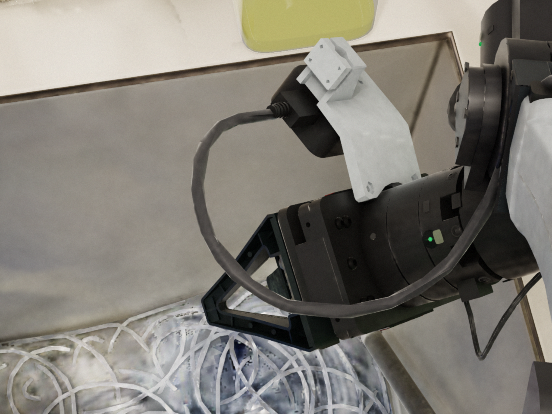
Input: Who's closer to the camera, the point at column 213, row 383 or the point at column 480, row 400?
A: the point at column 213, row 383
B: the point at column 480, row 400
Output: B
Input: From the camera's point of view, which is nearer: the point at column 228, row 364 or the point at column 461, row 381?
A: the point at column 461, row 381
B: the point at column 228, row 364
Output: A
Input: What's the camera depth reading for the long rod at column 412, row 394?
A: 1667 mm
B: 1122 mm
Output: B
Input: Between the long rod at column 412, row 394 and the point at column 164, row 57, what's the distance?
A: 579 mm
B: 1014 mm
C: 189 mm
D: 330 mm
Output: D
